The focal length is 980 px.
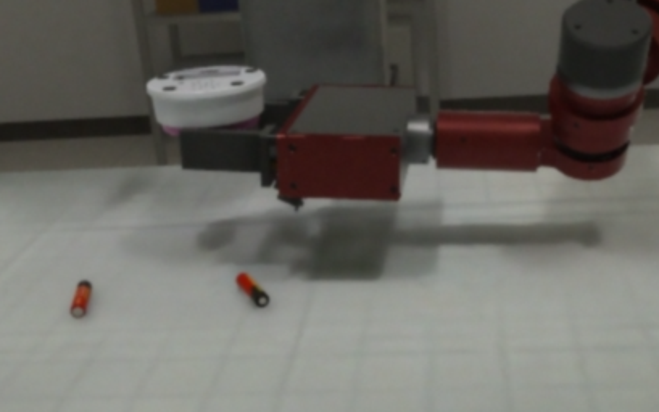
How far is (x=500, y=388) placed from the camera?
0.54 meters

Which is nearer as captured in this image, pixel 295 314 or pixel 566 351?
pixel 566 351

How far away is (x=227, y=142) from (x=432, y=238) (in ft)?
0.58

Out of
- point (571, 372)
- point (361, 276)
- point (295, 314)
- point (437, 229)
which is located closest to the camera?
point (571, 372)

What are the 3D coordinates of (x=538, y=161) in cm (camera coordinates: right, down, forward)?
(14.9, -3.2, 69.3)

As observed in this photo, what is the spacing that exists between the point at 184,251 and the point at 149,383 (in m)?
0.21

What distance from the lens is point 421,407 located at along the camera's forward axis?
527 millimetres

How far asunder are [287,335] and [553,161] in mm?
230

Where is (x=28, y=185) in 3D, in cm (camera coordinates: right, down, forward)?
(-29.5, -1.9, 97.6)

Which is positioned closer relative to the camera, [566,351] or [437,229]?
[566,351]

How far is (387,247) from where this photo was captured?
0.75 metres

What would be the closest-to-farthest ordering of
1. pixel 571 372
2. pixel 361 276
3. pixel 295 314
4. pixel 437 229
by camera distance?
pixel 571 372 < pixel 295 314 < pixel 361 276 < pixel 437 229

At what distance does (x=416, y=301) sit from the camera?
653 mm

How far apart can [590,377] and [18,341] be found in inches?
14.45

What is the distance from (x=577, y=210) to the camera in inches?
30.98

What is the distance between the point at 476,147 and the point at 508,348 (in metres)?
0.17

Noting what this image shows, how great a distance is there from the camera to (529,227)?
0.76m

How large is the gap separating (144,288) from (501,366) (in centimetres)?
28.1

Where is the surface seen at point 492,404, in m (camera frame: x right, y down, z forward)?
(0.088, 0.108, 0.524)

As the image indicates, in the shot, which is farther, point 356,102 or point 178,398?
point 356,102

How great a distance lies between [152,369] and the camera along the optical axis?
0.60 metres

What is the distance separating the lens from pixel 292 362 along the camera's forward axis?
58.8 cm

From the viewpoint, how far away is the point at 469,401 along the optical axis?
529 millimetres
